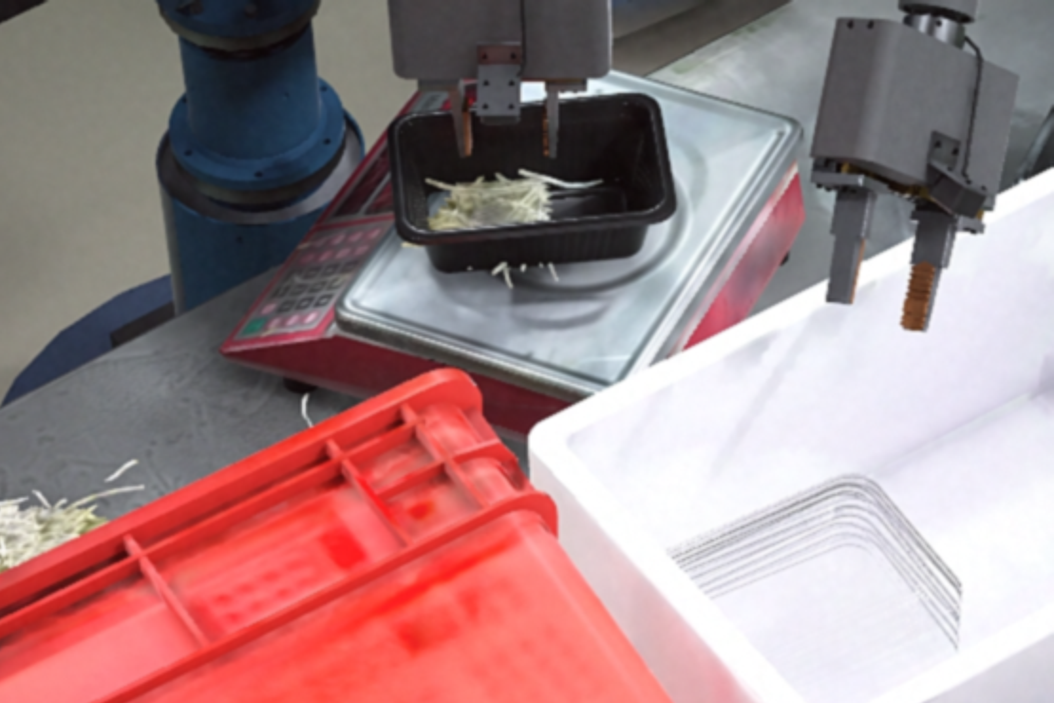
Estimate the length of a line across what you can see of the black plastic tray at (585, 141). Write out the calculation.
Actual size: about 18.3 cm
Opposite edges: (393, 197), (671, 171)
Size in pixels = sqrt((671 - 393)^2 + (197 - 171)^2) = 279 px
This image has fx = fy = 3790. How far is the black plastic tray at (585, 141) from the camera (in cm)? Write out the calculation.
Depth = focal length * actual size / size in pixels = 3790 * 18.3 / 279 = 248.6 cm
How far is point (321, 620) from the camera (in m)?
1.922
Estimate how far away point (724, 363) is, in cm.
230.1
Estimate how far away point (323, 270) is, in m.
2.569
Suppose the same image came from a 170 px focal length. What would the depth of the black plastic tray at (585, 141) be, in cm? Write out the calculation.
Depth = focal length * actual size / size in pixels = 170 * 18.3 / 279 = 11.2 cm
